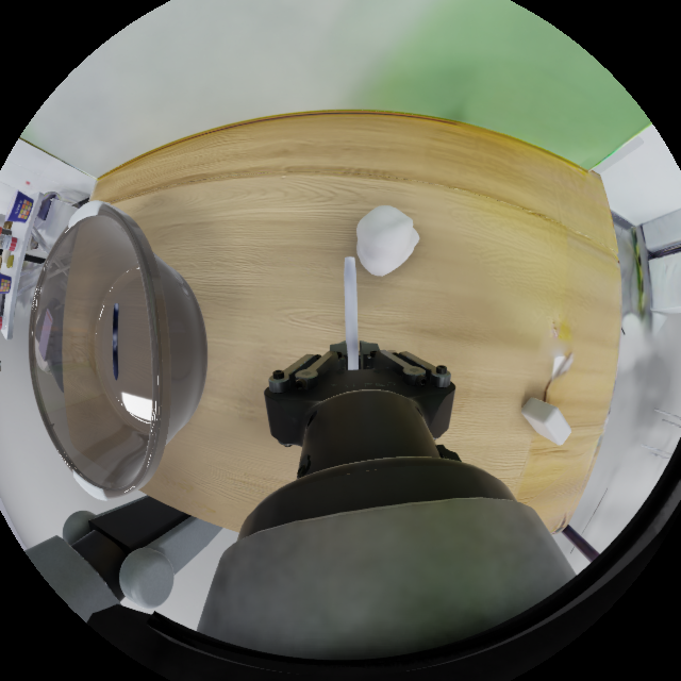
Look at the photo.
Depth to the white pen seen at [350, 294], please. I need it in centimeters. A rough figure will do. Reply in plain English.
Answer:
22 centimetres or so.
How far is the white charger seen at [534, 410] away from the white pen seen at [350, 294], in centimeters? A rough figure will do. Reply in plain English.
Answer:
I'd say 30 centimetres.
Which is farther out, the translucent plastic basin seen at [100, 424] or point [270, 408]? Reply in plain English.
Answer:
It's the translucent plastic basin seen at [100, 424].
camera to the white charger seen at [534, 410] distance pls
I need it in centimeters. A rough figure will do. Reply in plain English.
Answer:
Depth: 28 centimetres.
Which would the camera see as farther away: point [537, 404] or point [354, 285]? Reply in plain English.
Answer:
Point [537, 404] is the farther one.
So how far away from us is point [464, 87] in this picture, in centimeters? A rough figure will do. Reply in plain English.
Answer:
Roughly 23 centimetres from the viewpoint.
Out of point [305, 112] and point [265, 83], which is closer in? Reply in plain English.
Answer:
Point [265, 83] is in front.
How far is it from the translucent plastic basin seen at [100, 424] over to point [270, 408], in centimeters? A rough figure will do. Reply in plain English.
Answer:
It comes to 44 centimetres.
